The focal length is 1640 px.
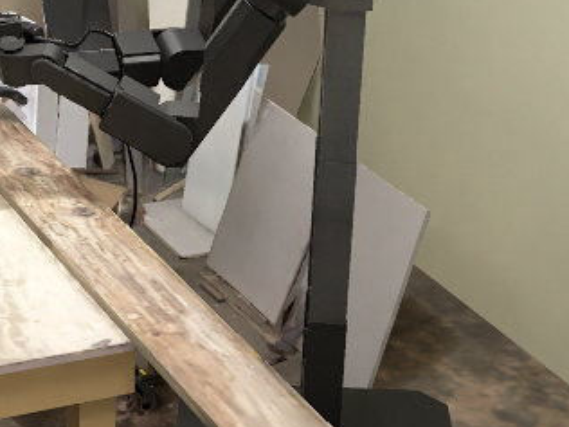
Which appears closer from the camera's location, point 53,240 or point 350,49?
point 53,240

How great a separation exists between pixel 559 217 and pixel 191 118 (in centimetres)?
161.9

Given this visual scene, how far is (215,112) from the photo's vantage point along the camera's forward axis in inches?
114.97

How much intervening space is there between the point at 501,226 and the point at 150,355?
227.6 cm

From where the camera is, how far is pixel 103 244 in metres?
2.728

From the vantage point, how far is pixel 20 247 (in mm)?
2748

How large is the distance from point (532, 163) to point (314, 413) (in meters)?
2.221

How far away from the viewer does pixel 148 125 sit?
2.909 meters

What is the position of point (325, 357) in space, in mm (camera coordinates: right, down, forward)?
(81, 290, 3311)

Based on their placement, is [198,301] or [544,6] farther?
[544,6]

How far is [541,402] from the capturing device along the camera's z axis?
424.1 centimetres

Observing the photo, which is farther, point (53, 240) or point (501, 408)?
point (501, 408)

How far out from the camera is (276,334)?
14.761ft

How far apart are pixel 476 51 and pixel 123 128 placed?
182.0 cm

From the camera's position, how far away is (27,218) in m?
2.824

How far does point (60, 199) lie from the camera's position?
2896 mm

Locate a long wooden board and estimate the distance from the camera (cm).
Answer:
(26, 177), 297.8 cm

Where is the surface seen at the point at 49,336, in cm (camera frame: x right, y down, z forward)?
(-35.3, 18.4, 246.5)
